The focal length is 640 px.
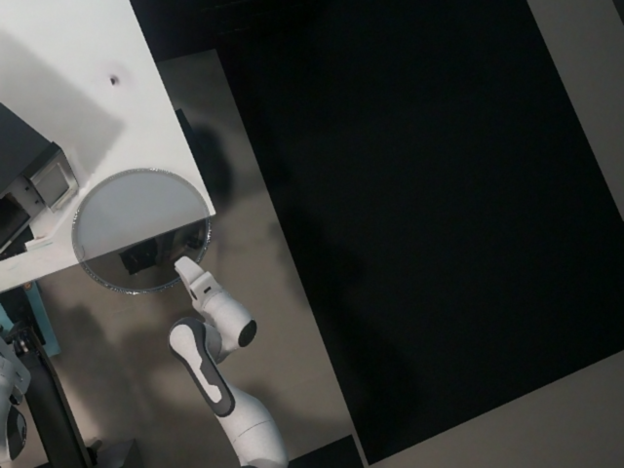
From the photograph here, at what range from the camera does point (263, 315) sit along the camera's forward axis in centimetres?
259.5

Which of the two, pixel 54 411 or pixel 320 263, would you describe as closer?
pixel 54 411

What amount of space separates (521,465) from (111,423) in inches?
65.95

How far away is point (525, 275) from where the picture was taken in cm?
288.3

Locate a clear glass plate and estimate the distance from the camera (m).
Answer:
(154, 227), 1.775 m

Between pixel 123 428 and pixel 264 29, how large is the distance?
1.703 meters

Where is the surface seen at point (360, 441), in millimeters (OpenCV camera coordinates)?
(193, 828, 2570)

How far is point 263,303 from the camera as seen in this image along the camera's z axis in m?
2.605

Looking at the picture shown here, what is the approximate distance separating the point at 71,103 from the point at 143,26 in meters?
0.653

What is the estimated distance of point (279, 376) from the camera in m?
2.558

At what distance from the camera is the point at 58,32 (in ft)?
6.145

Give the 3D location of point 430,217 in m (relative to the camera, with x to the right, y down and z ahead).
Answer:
(0.523, -0.071, 2.839)

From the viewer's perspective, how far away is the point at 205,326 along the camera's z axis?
155.9 cm

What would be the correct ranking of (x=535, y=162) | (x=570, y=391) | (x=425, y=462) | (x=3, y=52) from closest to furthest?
(x=3, y=52) → (x=425, y=462) → (x=570, y=391) → (x=535, y=162)

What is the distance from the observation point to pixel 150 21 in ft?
7.689

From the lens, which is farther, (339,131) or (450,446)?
(339,131)

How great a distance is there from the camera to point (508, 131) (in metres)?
3.019

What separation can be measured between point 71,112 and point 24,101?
12.8 cm
